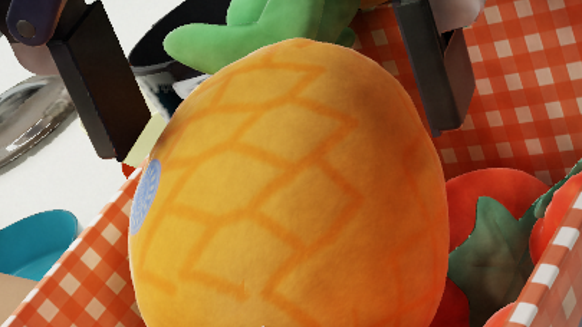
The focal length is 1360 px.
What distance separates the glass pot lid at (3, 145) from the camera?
810 millimeters.
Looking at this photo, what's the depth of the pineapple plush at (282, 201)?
329 millimeters.
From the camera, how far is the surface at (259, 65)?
353 millimeters.
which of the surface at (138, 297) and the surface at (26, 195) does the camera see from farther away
The surface at (26, 195).
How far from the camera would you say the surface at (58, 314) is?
387 millimeters.
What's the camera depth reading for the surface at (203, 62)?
401 millimeters.
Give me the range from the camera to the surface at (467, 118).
414 millimeters.
